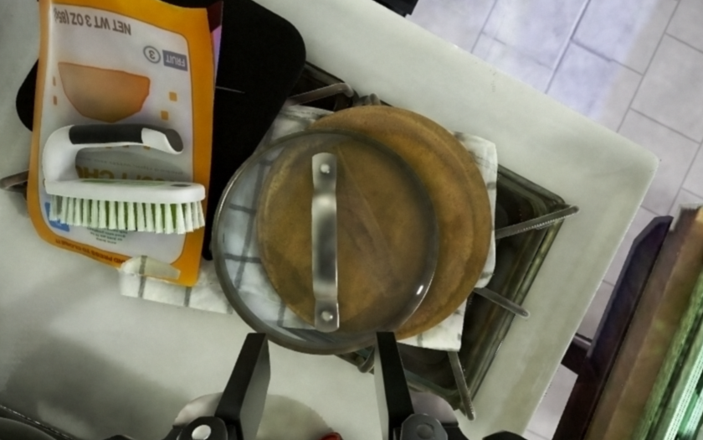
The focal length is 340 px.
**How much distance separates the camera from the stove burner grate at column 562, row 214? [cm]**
28.4 cm

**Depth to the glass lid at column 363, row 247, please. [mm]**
241 mm

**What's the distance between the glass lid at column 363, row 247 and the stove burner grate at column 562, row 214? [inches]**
6.7 in

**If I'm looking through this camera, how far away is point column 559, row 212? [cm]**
28.6 cm

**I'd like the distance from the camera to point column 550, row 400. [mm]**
1289 mm

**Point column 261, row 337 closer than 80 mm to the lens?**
No

